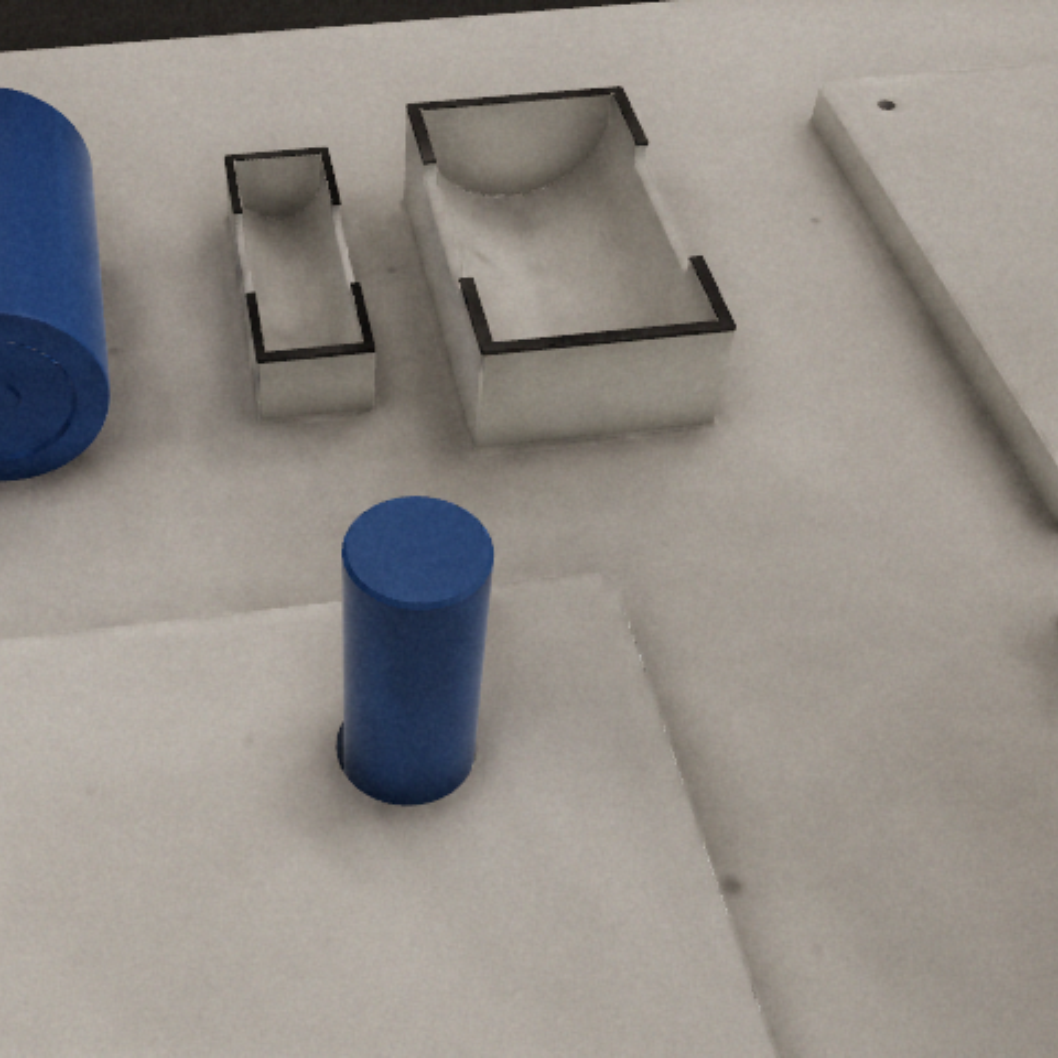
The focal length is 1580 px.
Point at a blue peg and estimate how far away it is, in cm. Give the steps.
Position in the image: (413, 624)
Endpoints: (342, 651), (484, 651)
Apparent size = 484 - 342 = 142 px
Actual size ≈ 1.6 cm
Distance from the camera = focal length × actual size / apparent size = 1580 × 1.6 / 142 = 17.8 cm
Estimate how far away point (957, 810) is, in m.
0.202
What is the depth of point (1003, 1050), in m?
0.181
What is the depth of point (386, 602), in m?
0.161
